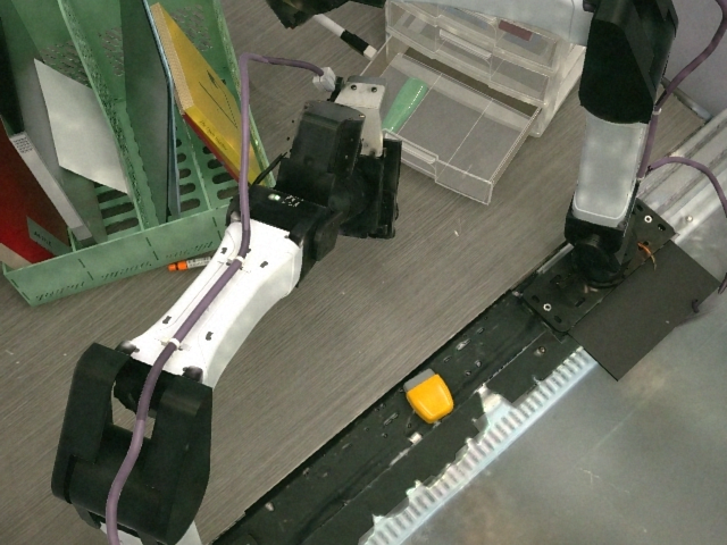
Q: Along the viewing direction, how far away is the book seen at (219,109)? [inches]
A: Maybe 44.5 inches.
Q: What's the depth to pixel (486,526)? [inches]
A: Its depth is about 40.4 inches.
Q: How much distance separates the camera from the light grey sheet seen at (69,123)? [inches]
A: 41.7 inches.
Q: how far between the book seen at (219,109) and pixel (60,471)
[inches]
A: 22.8 inches
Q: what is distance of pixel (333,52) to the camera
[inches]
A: Its depth is about 51.2 inches.
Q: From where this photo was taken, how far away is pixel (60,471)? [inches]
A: Around 25.8 inches.
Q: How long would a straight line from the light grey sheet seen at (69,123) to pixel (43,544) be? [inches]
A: Around 18.2 inches.
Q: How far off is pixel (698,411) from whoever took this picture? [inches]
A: Close to 42.2 inches.
